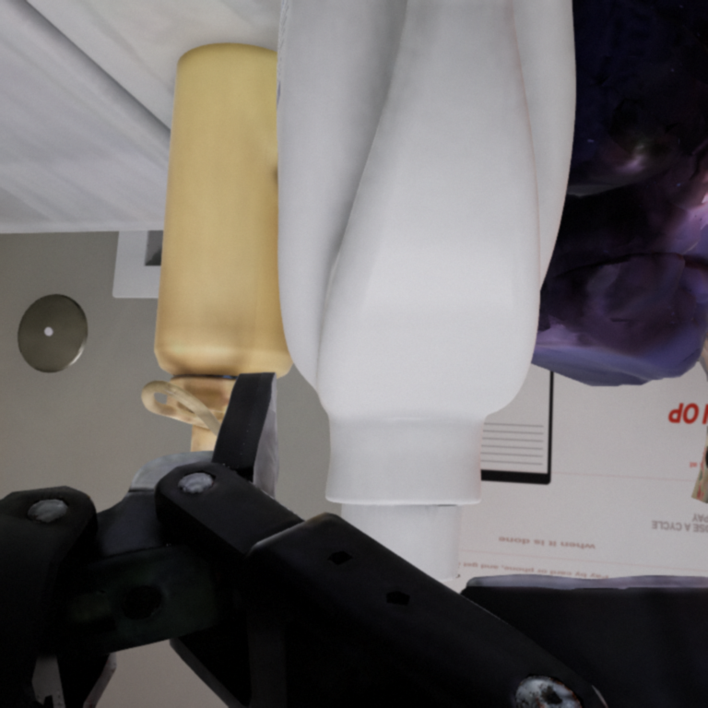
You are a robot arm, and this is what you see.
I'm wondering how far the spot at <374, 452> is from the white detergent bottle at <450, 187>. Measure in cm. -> Roughly 10.1 cm.
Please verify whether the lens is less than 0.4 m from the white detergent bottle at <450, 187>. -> Yes.
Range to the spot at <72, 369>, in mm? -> Roughly 1086 mm.
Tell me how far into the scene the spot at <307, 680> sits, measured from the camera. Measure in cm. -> Roughly 9.6 cm.
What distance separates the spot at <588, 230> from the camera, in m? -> Roughly 0.383 m.
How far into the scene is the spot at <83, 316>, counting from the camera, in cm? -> Roughly 109.2 cm.
